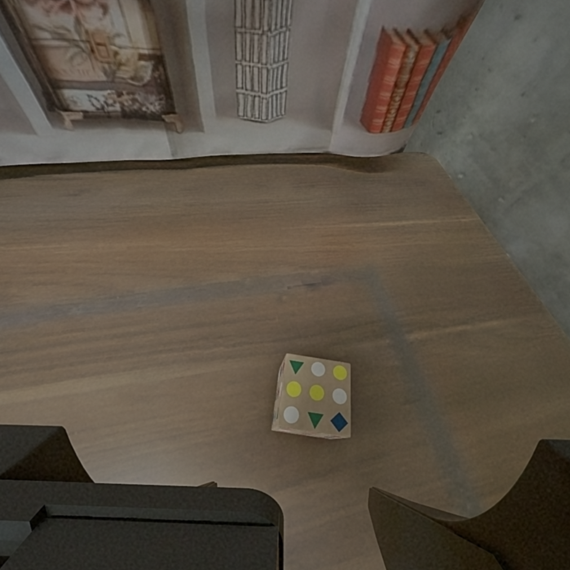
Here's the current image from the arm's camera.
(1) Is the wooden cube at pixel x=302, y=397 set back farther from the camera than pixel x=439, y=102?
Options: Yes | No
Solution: No
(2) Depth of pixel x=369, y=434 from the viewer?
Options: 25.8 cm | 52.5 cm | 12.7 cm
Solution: 25.8 cm
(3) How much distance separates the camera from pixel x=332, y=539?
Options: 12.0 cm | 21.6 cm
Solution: 21.6 cm
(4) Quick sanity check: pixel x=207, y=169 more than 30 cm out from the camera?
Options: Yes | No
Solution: Yes
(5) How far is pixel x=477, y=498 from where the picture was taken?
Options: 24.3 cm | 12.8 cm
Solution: 24.3 cm
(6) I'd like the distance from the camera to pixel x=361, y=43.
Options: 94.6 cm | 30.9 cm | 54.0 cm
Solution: 30.9 cm
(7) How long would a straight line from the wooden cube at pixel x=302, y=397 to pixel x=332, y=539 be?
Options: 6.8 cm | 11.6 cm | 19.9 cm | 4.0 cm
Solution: 11.6 cm
